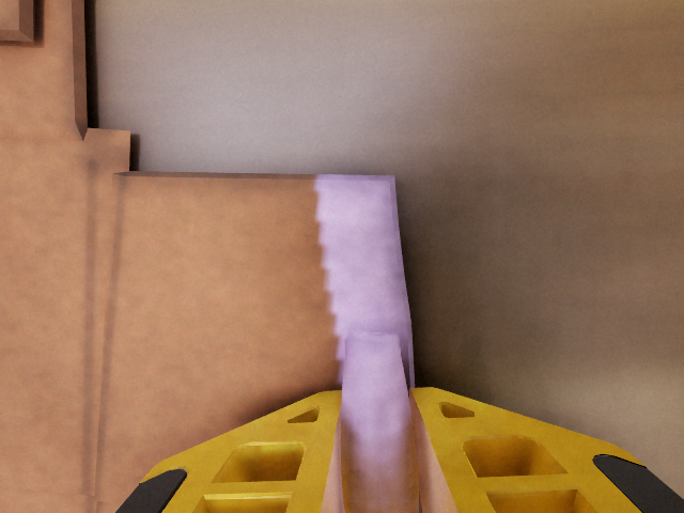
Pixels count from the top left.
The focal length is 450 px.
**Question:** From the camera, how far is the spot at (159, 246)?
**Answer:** 4 in

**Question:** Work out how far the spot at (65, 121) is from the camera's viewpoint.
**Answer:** 3 in

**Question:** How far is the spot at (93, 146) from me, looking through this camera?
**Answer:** 4 in

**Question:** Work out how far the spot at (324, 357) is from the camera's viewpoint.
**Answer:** 4 in

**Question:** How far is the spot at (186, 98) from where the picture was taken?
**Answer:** 4 in

